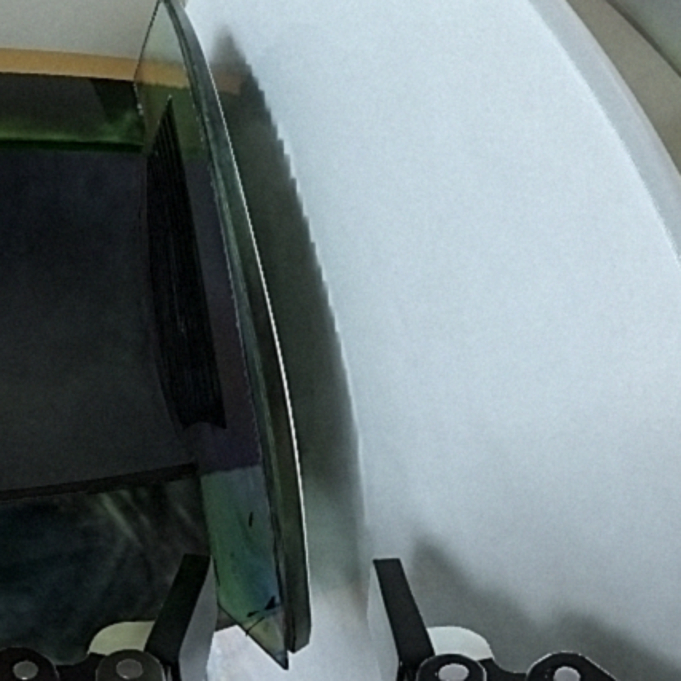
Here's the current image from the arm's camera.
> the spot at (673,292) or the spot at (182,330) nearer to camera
spot at (673,292)
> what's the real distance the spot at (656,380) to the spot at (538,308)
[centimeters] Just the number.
3.1
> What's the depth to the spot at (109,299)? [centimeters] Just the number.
20.3
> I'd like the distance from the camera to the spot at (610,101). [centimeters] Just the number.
8.9
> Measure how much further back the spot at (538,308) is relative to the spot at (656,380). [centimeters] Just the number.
2.1
